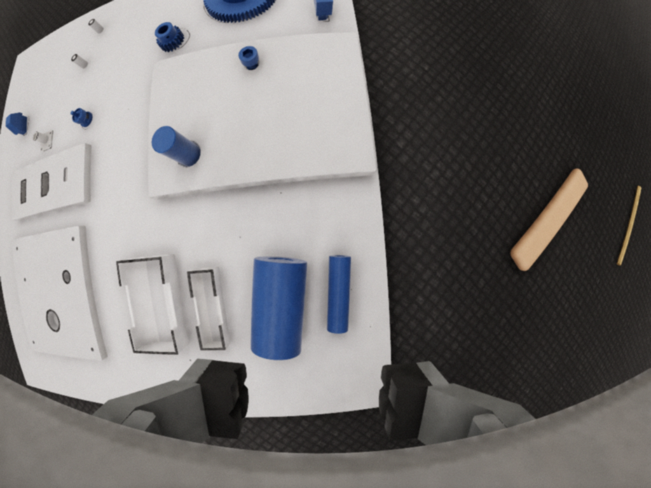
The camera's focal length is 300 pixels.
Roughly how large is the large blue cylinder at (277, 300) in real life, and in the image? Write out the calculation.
Actual span ≈ 6.2 cm
Edges: (273, 360), (280, 256)
Span in pixels = √((280 - 273)² + (360 - 256)²) = 104 px
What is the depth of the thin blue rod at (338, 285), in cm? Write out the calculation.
Actual span ≈ 4.9 cm
Edges: (337, 333), (340, 255)
Span in pixels = √((340 - 337)² + (333 - 255)²) = 78 px
Distance from the camera = focal length · actual span / span in pixels = 300 · 4.9 / 78 = 18.8 cm
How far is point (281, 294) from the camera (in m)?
0.16
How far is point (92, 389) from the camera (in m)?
0.19
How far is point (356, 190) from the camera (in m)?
0.19
